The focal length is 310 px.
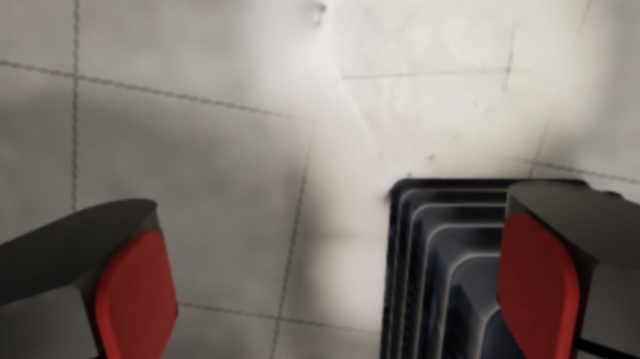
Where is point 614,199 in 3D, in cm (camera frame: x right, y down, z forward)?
(7.9, 0.5, 8.2)

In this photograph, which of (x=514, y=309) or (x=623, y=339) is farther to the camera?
(x=514, y=309)

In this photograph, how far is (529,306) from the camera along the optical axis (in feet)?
0.257

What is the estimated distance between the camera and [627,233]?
66 millimetres

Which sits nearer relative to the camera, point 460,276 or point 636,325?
point 636,325

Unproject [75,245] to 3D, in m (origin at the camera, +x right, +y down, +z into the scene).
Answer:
(-0.057, 0.015, 0.077)

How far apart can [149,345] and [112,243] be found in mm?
28

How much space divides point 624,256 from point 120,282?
102 millimetres

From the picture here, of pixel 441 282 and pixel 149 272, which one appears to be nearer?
pixel 149 272

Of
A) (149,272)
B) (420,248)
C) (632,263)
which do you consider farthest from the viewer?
(420,248)

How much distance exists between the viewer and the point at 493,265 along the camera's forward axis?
0.339m

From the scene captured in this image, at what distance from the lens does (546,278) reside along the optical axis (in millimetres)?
70

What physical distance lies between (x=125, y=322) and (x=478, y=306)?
1.036 feet

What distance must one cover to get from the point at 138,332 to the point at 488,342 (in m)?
0.293

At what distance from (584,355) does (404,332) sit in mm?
538

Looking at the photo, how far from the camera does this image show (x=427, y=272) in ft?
1.403

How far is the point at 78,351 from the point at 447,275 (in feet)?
1.242

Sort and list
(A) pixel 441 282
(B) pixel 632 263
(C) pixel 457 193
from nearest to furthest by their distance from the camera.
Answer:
(B) pixel 632 263
(A) pixel 441 282
(C) pixel 457 193

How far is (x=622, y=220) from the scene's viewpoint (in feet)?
0.234

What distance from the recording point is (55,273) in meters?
0.066

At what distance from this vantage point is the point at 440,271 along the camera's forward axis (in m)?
0.400

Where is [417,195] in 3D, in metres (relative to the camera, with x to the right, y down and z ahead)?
(0.174, 0.025, 0.552)

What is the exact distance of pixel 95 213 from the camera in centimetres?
9.4
